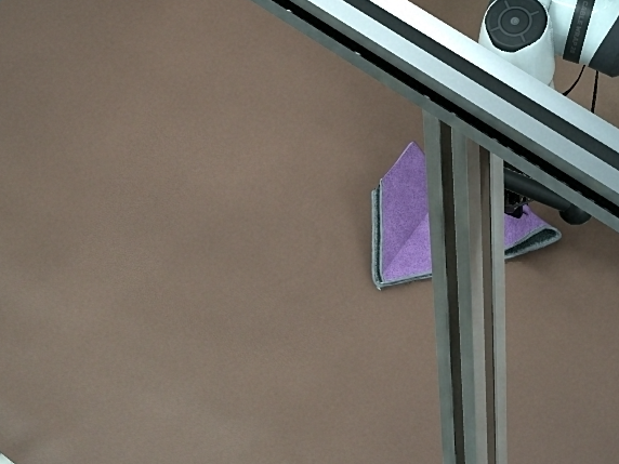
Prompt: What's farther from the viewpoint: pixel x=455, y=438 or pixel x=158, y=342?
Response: pixel x=158, y=342

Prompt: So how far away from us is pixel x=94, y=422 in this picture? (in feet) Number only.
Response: 9.1

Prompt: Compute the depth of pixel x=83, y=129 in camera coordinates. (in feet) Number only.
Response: 9.9

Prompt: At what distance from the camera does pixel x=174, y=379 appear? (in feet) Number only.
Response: 9.2

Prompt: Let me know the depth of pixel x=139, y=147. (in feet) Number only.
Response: 9.8

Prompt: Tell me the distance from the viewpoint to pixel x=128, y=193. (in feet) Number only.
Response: 9.7

